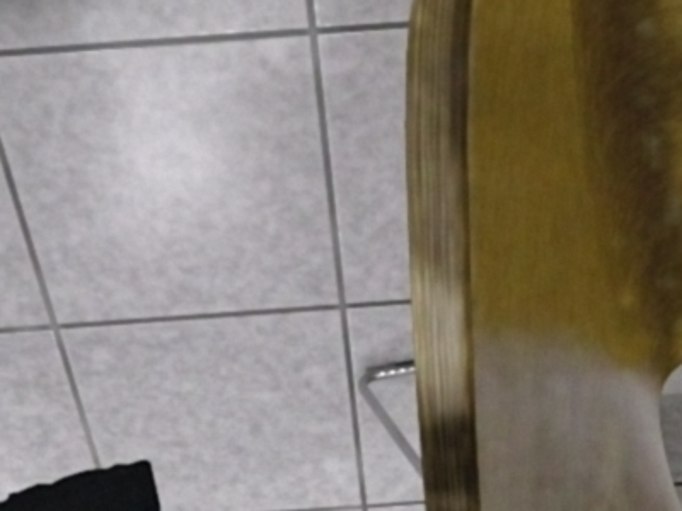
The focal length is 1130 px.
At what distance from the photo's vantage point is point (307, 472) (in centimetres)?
131.1

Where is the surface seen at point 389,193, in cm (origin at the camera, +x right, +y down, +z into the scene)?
(4.8, -6.0, 110.4)

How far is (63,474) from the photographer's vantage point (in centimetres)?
131.0

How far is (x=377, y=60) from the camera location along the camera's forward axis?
3.375 feet

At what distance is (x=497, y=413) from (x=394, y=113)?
2.856 feet

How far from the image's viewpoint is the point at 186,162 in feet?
3.562

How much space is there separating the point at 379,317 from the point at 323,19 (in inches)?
12.94

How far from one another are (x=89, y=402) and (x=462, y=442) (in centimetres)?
112.5

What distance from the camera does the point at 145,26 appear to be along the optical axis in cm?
101.2

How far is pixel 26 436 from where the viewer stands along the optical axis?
4.192 ft

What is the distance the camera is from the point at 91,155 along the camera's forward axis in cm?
108.2

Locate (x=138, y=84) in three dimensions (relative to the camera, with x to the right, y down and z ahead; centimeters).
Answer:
(-18.0, -15.2, 104.2)

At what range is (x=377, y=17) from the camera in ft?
3.304

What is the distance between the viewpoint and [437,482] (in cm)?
17.5

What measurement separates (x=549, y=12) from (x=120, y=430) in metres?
1.058

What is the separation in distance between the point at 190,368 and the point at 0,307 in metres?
0.202

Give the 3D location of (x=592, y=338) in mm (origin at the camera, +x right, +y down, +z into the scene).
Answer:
(89, 29, 396)

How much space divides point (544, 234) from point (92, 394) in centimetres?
101.4
